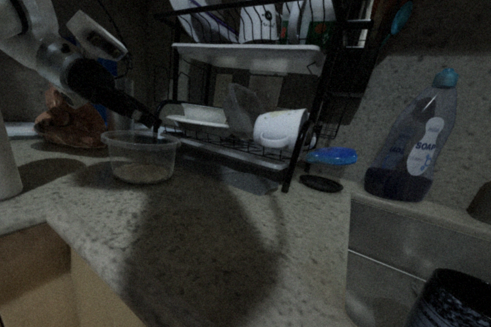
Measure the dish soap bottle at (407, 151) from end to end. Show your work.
Real size ≈ 24.7 cm
Edges: (390, 199), (432, 86)
Apparent size = √((432 − 390)² + (199 − 86)²) = 121 px
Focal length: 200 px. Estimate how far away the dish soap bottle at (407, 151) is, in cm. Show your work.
Depth = focal length × real size / apparent size = 200 × 24.7 / 121 = 40.8 cm
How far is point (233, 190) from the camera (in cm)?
38.7
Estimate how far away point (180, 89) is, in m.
0.847
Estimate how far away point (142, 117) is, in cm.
39.3
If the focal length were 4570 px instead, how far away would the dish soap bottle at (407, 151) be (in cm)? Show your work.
Depth = focal length × real size / apparent size = 4570 × 24.7 / 121 = 932.9 cm
